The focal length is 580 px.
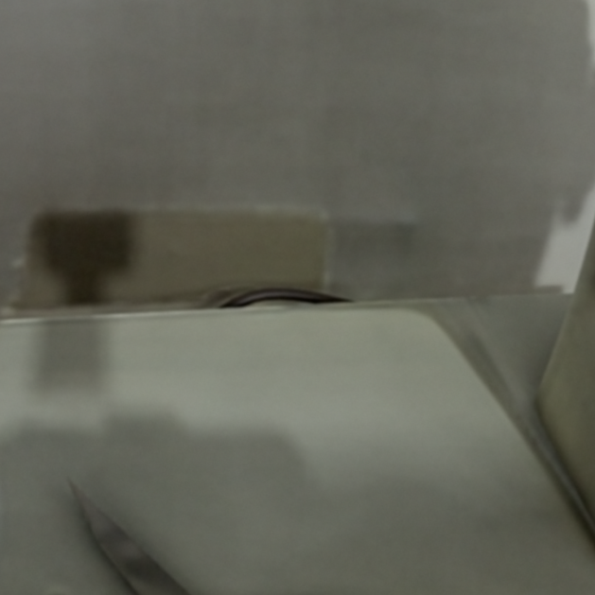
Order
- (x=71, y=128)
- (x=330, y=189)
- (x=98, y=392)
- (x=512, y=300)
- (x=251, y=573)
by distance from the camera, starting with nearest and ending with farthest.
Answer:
(x=251, y=573) → (x=98, y=392) → (x=512, y=300) → (x=71, y=128) → (x=330, y=189)

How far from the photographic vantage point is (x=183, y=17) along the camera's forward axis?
9.32 inches

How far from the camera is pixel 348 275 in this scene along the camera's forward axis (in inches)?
13.06

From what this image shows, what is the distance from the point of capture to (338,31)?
255 mm

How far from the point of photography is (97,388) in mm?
153

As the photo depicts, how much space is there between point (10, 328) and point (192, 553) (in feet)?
0.335

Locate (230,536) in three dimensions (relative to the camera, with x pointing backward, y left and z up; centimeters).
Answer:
(-11.9, 1.3, -5.2)

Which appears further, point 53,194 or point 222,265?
point 222,265

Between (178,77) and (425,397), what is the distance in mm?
182

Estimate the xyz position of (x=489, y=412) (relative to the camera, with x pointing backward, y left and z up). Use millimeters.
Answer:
(-161, -57, -33)

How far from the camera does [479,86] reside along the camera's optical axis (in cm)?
28.4

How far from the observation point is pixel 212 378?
16.2 cm

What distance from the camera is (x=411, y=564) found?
0.384 feet

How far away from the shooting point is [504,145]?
306 millimetres

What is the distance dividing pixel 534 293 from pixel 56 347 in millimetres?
312

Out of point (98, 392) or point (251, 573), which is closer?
point (251, 573)

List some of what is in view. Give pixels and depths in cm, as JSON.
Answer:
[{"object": "small scissors", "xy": [155, 592], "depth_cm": 10.0}]

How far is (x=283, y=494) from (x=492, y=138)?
0.802ft
